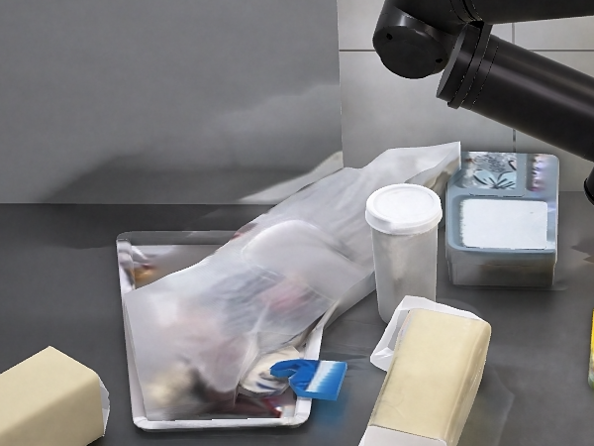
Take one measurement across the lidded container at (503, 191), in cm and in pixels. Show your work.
Physical size ≈ 12.5 cm
Edge pixels: (445, 217), (557, 220)
Size in the image = sqrt((557 - 445)^2 + (220 - 217)^2) = 112 px
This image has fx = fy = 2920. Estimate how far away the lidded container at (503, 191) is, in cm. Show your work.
Distance = focal length * physical size / size in the image = 2920 * 12.5 / 112 = 325.9 cm
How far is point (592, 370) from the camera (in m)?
3.084
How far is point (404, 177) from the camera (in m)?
3.299
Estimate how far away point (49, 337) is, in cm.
320.0
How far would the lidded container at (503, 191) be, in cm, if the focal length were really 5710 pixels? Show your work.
Distance = focal length * physical size / size in the image = 5710 * 12.5 / 112 = 637.3 cm
